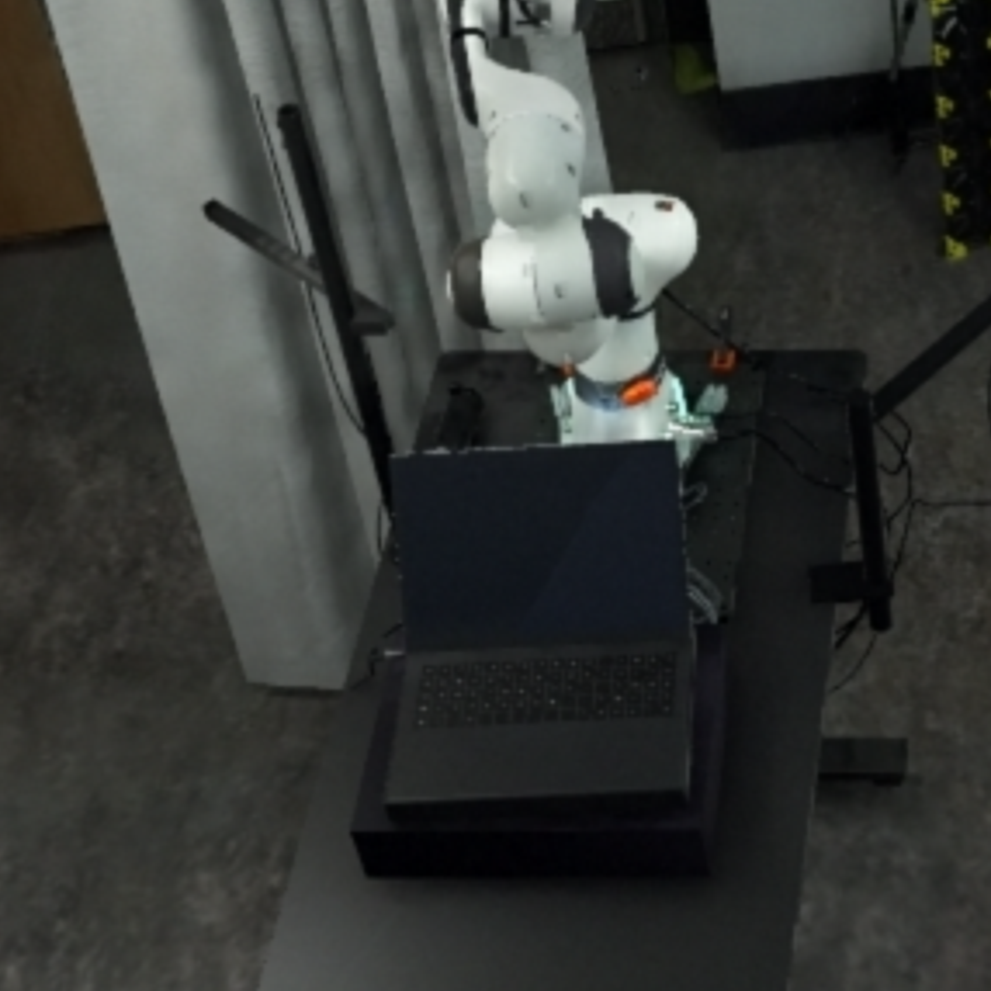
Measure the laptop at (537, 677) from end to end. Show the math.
True span ~ 42.0 cm
Edge pixels: (527, 447), (544, 813)
Apparent span = sqrt((544 - 527)**2 + (813 - 447)**2) = 366 px
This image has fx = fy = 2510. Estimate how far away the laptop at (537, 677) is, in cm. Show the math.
Depth = focal length * true span / apparent span = 2510 * 42.0 / 366 = 288.0 cm
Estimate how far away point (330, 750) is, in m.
3.040
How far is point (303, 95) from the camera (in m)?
3.571
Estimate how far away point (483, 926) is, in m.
2.831
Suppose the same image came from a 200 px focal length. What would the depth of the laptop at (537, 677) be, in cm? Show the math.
Depth = focal length * true span / apparent span = 200 * 42.0 / 366 = 23.0 cm
